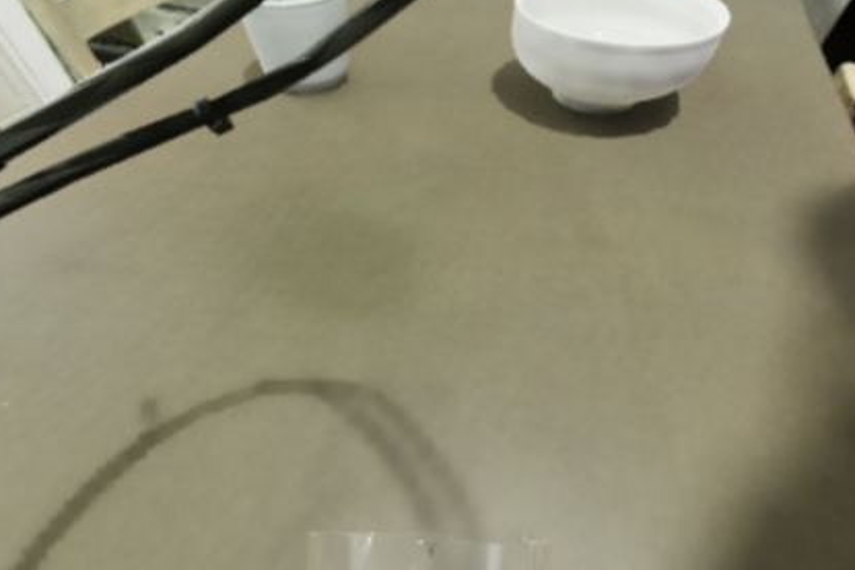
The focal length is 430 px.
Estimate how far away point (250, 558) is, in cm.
16.8
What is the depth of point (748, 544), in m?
0.17
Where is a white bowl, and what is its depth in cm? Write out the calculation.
Position in the image: (592, 60)
Opposite edges: (513, 43), (719, 43)
Span in pixels = 719 − 513 = 206 px
Actual span ≈ 14.7 cm
Distance = focal length × actual span / span in pixels = 430 × 14.7 / 206 = 30.7 cm
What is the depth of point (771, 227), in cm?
28.5
